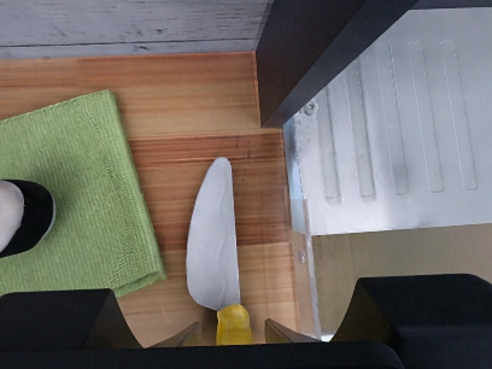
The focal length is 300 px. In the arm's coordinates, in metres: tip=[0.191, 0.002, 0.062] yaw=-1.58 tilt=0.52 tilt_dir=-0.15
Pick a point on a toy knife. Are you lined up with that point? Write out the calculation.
Toy knife: pixel (214, 247)
Going straight down, the gripper lands at: (231, 322)
Error right in the image ≈ -0.007 m
Error up in the image ≈ 0.038 m
Image right, in the arm's axes = (cos(yaw), sin(yaw)) = (cos(-1.58), sin(-1.58)) = (-0.009, -1.000)
Image up, in the arm's axes = (-sin(yaw), cos(yaw)) = (1.000, -0.009)
Move = error right × image right + error up × image up = -0.007 × (-0.009, -1.000) + 0.038 × (1.000, -0.009) = (0.038, 0.007) m
Target = tip + move = (0.191, 0.002) + (0.038, 0.007) = (0.229, 0.009) m
Distance to move = √(0.038² + 0.007²) = 0.039 m
Lined up (within 0.02 m)? 0.039 ≥ 0.02, so no
